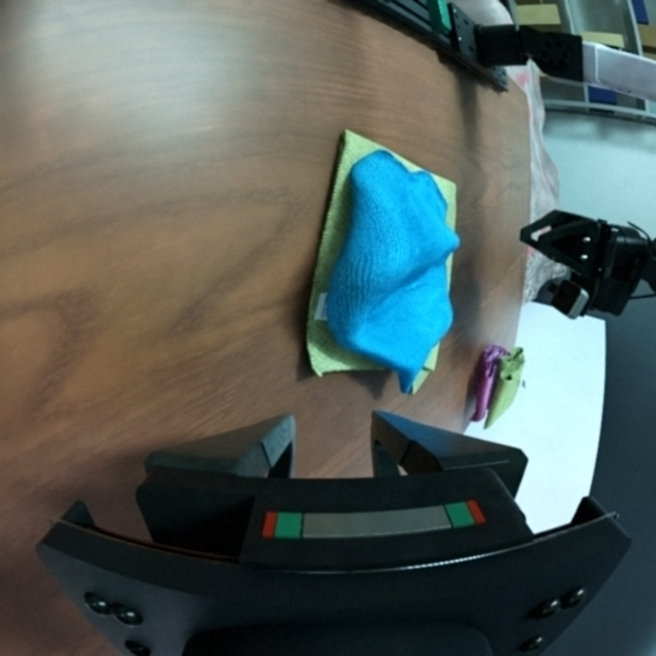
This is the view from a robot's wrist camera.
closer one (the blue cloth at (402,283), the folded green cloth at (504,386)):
the blue cloth
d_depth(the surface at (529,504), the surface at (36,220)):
42.1cm
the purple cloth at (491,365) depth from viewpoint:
60.5cm
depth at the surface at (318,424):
27.0cm
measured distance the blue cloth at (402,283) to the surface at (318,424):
13.6cm
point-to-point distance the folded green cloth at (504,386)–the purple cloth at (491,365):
5.5cm
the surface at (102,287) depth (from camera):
12.4cm
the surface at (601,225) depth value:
28.1cm
